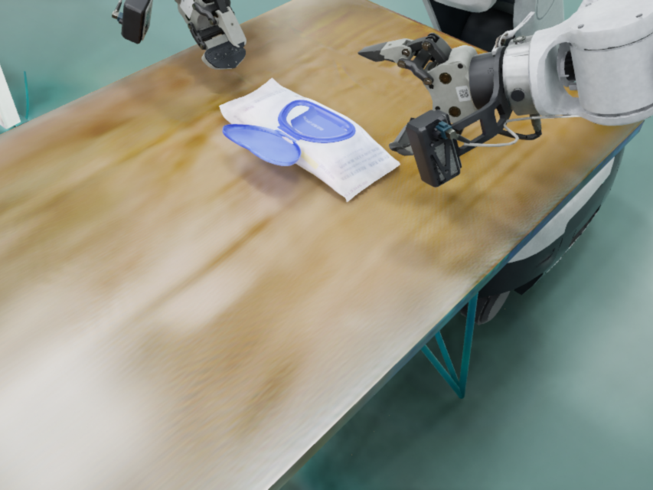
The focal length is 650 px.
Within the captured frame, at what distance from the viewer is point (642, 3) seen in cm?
56.8

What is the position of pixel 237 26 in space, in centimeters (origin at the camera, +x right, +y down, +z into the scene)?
(-12.0, -29.5, 87.7)

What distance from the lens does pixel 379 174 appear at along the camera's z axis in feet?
2.677

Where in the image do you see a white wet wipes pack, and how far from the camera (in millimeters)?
(350, 151), 817 millimeters

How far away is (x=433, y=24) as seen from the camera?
1.348 m

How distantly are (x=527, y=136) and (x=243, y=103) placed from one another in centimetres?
39.1

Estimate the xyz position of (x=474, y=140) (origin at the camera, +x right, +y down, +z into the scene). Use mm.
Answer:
(143, -102, 640)

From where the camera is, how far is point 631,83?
0.581 metres

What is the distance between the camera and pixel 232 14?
873mm

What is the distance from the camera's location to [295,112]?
0.864 meters

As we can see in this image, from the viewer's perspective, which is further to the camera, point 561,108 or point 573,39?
point 561,108

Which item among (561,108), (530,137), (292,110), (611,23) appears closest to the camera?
(611,23)

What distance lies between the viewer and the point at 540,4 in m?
1.139

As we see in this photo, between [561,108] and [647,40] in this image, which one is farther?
[561,108]

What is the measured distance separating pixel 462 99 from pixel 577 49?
0.123 meters

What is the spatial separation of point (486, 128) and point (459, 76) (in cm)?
6.6

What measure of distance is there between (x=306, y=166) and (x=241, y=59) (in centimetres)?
23.1

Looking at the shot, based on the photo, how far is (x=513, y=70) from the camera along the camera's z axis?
0.622 meters
